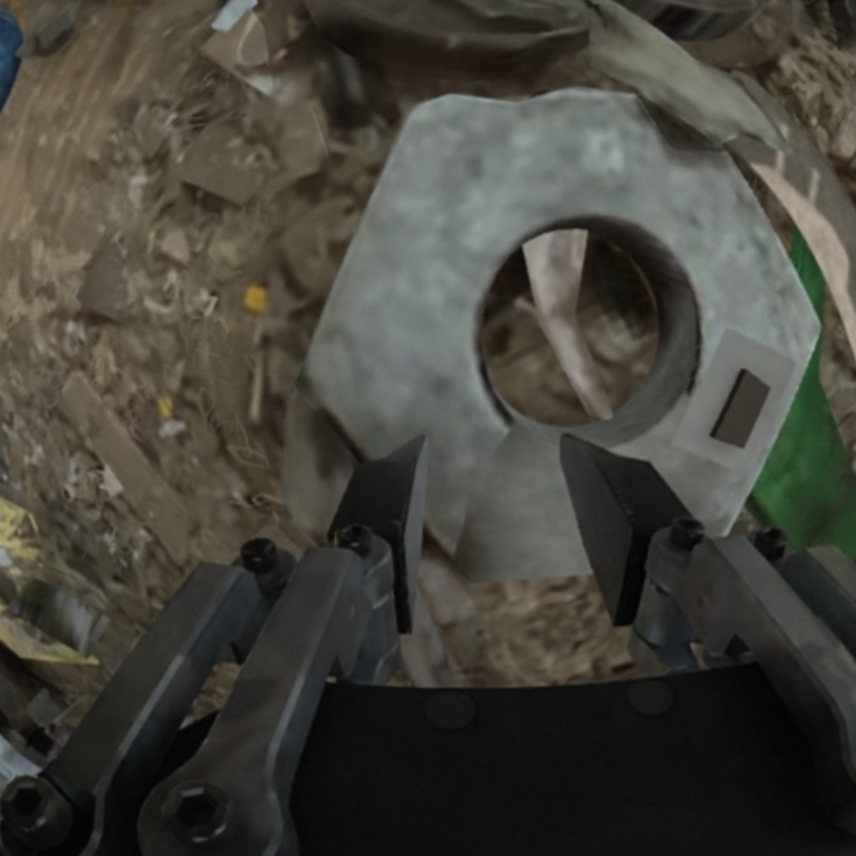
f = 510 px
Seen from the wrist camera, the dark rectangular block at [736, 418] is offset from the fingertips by 8.3 cm to the right.
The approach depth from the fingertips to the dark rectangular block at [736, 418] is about 1.9 cm.
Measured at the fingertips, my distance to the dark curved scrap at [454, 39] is 13.5 cm.
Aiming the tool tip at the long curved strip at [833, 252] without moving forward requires 15.1 cm to the right and 6.2 cm up.
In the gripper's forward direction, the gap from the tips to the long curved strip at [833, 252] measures 6.0 cm.
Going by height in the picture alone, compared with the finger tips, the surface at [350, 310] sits higher.
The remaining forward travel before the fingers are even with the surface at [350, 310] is 2.6 cm.
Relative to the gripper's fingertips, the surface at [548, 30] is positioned 2.3 cm to the right, 13.6 cm up and 6.1 cm forward.
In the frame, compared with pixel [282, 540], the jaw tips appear higher.
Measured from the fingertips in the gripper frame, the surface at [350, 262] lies 4.1 cm to the left, 4.7 cm up and 2.8 cm forward.
